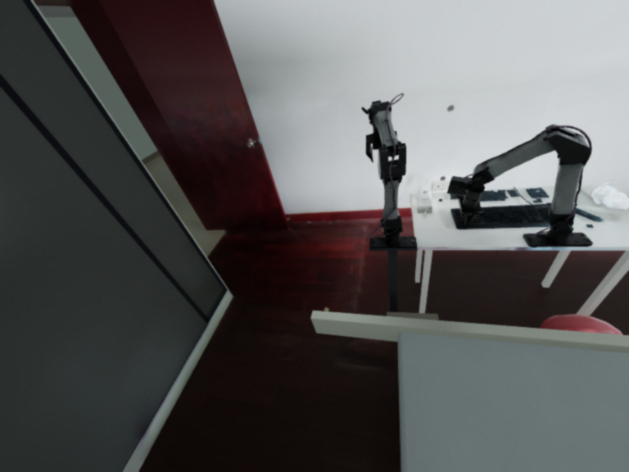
- Depth reading at the white crumpled bag @ (621, 198)? I need it in inches.
- Approximately 41.6 inches.
- What is the depth value of pixel (590, 226)? I need it in inches.
- Approximately 39.5 inches.
- For this image, determine the depth of pixel (455, 188). I need it in inches.
- Approximately 40.4 inches.
- Depth reading at pixel (504, 225)? I need it in inches.
- Approximately 43.3 inches.
- Looking at this photo, is pixel (386, 125) or pixel (398, 240) farther from where the picture was taken?
- Pixel (398, 240).
- I want the one farther from the camera, pixel (382, 142) or pixel (394, 220).
- Pixel (394, 220).
